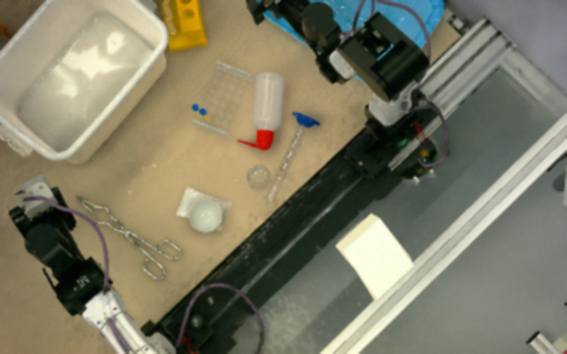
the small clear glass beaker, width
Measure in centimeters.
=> Approx. 5 cm.
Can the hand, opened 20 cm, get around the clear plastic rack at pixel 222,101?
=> Yep.
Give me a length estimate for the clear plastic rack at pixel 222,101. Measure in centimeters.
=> Approx. 13 cm.
